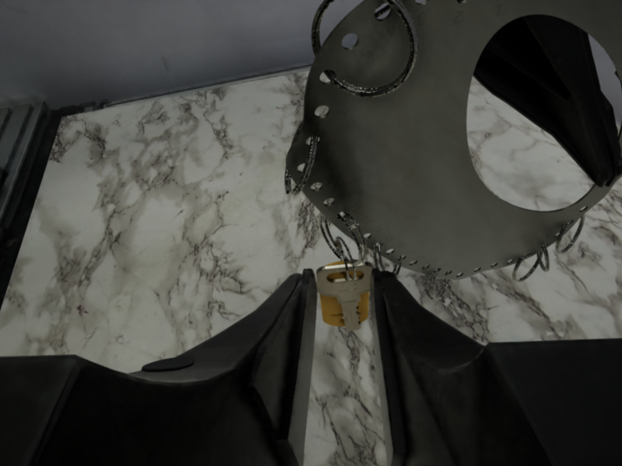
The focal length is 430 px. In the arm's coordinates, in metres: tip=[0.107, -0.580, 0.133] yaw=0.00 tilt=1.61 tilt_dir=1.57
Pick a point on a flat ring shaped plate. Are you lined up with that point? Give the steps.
Flat ring shaped plate: at (412, 130)
Where the gripper would land, going straight down: (365, 449)
Error right in the picture: about 0.024 m
Error up in the picture: about 0.015 m
Picture right, in the arm's axes = (cos(yaw), sin(yaw)) = (cos(0.00), sin(0.00)) = (1.000, 0.000)
Picture up, in the arm's axes = (-sin(yaw), cos(yaw)) = (0.000, 1.000)
Move = error right * picture right + error up * picture up = 0.024 * (1.000, 0.000) + 0.015 * (0.000, 1.000) = (0.024, 0.015) m
New position = tip + move = (0.107, -0.580) + (0.024, 0.015) = (0.131, -0.565) m
Distance to move = sqrt(0.024^2 + 0.015^2) = 0.028 m
Lined up (within 0.02 m)? 0.028 >= 0.02, so no
